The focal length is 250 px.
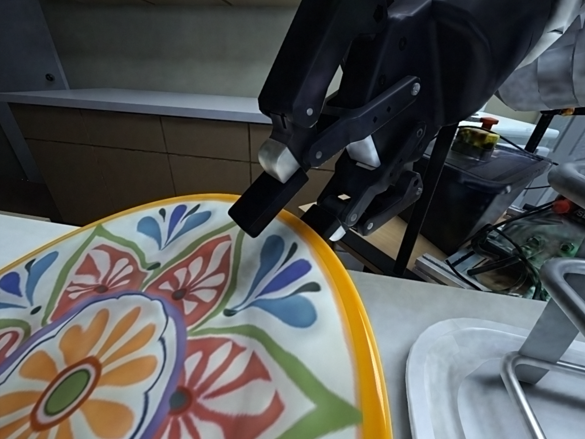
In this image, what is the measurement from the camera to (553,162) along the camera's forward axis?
0.58 meters

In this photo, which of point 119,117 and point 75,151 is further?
point 75,151

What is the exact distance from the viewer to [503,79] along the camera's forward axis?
0.12 metres

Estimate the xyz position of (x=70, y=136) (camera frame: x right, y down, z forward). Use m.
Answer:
(-1.223, -0.457, 1.378)

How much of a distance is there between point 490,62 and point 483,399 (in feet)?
0.55

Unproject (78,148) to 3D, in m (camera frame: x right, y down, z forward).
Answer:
(-1.203, -0.397, 1.408)

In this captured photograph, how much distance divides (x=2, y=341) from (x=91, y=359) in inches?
2.74

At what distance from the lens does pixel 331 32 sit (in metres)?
0.09

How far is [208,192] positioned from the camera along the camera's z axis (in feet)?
4.55

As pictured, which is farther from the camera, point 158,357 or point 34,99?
point 34,99

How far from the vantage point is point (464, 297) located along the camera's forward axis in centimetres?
21.2

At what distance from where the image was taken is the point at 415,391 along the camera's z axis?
0.411ft

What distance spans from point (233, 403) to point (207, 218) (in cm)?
11.2

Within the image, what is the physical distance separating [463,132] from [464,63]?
24.86 inches

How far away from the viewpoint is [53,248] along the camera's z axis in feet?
0.60

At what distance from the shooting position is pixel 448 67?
0.12m

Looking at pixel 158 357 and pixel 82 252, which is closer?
pixel 158 357
